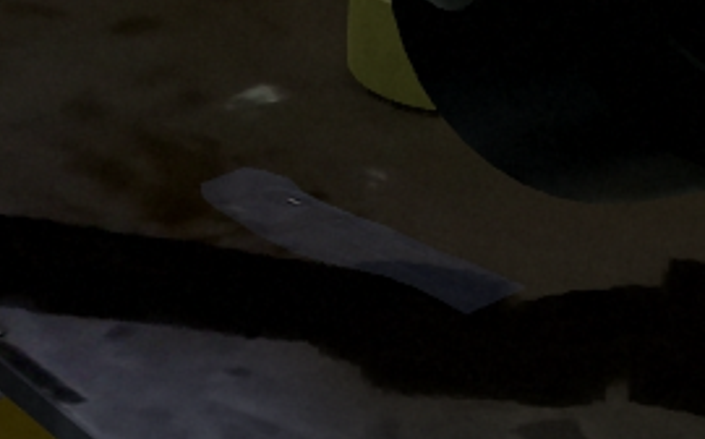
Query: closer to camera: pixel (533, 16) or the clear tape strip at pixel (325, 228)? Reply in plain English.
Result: Measured from the camera, the closer of pixel (533, 16) and the clear tape strip at pixel (325, 228) is pixel (533, 16).
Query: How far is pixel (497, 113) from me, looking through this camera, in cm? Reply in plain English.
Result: Measured from the camera, pixel (497, 113) is 41.1 cm away.
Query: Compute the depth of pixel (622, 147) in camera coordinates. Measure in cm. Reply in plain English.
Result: Relative to the camera, pixel (622, 147) sits at a depth of 39.1 cm.
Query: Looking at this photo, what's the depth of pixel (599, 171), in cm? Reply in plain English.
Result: The scene depth at pixel (599, 171) is 40.8 cm.
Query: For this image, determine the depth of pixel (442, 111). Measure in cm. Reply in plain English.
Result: The distance from the camera to pixel (442, 111) comes out to 42.7 cm.
